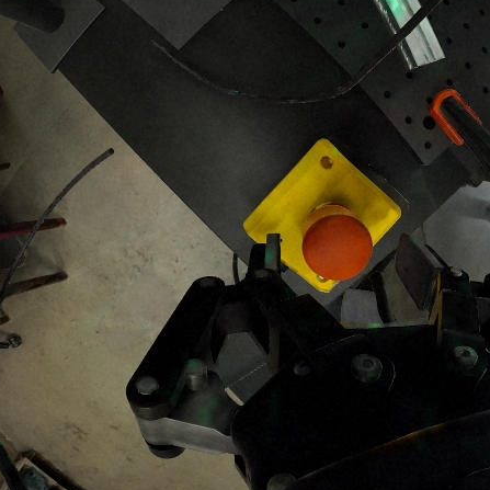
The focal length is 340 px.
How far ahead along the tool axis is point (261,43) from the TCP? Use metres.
0.120
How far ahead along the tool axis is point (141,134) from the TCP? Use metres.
0.110
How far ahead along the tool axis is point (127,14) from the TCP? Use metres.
0.125
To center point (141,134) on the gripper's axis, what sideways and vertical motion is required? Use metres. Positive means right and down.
-0.138, -0.045
